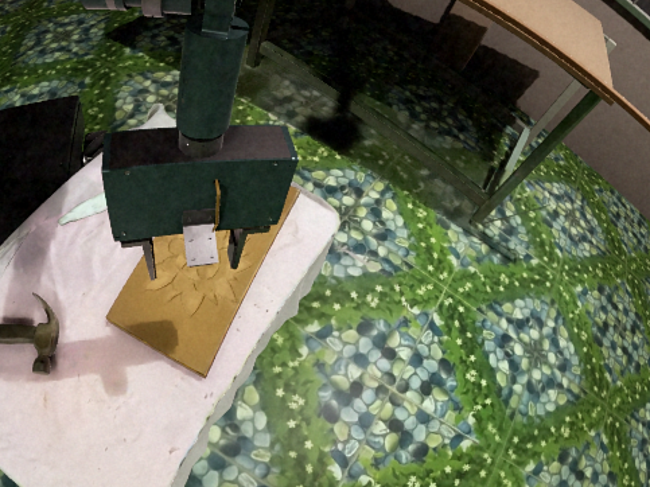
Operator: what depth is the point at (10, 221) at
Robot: approx. 0.80 m
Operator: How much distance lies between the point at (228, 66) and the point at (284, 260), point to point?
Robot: approx. 0.47 m
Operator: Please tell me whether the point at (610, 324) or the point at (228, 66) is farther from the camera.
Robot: the point at (610, 324)
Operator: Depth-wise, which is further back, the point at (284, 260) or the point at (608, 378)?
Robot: the point at (608, 378)
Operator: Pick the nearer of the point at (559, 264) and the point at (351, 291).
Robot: the point at (351, 291)
